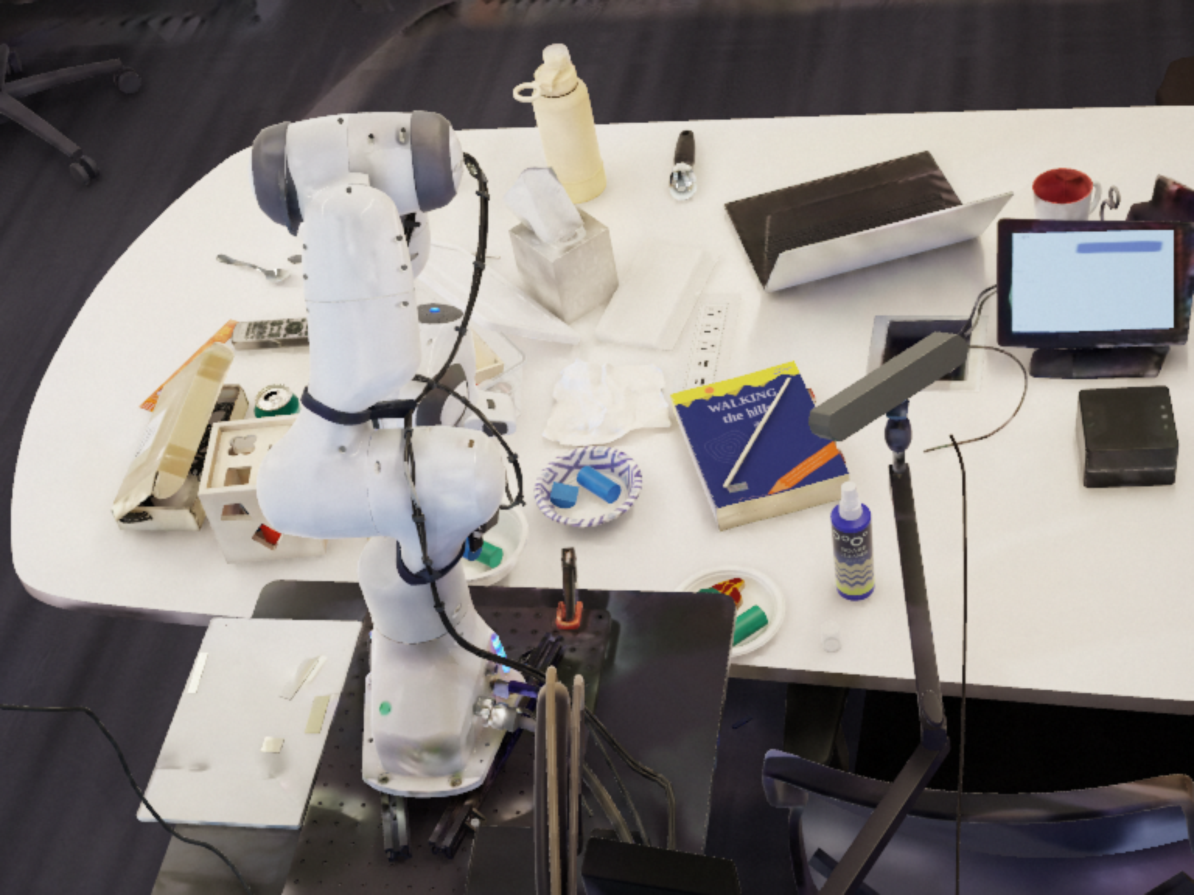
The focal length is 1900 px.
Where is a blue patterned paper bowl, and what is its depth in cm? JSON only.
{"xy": [602, 513], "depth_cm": 260.5}
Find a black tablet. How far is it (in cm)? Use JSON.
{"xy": [1067, 299], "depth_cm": 262.2}
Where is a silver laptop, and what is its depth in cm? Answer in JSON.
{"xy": [904, 216], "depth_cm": 294.3}
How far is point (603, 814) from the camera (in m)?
2.08
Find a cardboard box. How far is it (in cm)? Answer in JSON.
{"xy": [160, 437], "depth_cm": 271.0}
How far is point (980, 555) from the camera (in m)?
2.46
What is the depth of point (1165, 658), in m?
2.30
